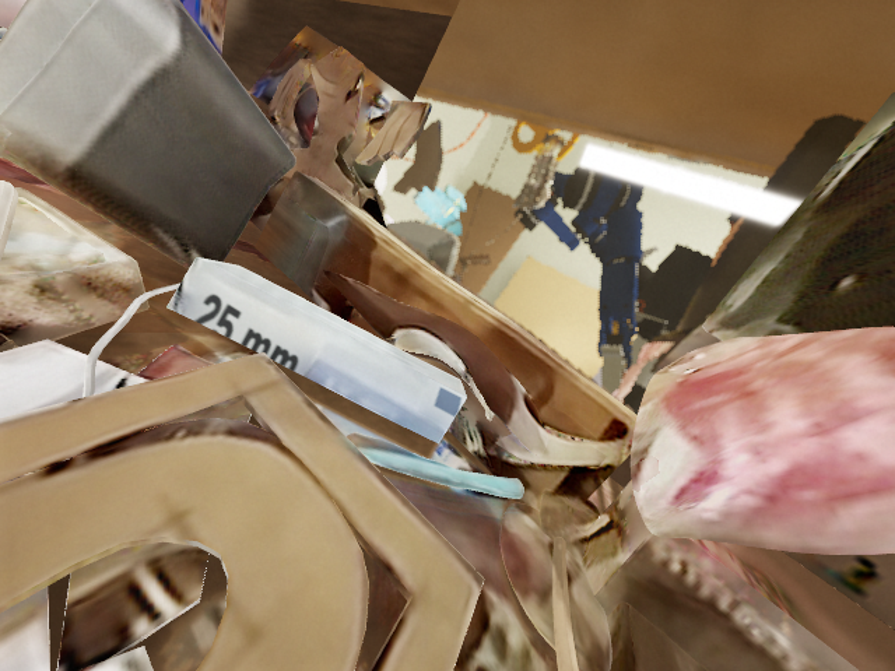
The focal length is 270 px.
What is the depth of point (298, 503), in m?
0.071
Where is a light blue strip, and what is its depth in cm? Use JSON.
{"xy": [423, 466], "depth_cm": 11.2}
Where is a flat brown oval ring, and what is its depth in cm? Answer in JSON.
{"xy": [238, 473], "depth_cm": 7.1}
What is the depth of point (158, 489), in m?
0.062
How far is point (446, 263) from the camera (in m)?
0.210
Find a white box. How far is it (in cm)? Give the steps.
Pixel: (230, 292)
Opposite edges: (184, 277), (457, 414)
Span in the image = √((457 - 184)² + (414 - 277)²) = 305 px
Actual span ≈ 12.2 cm
Distance from the camera = focal length × actual span / span in the image = 270 × 12.2 / 305 = 10.8 cm
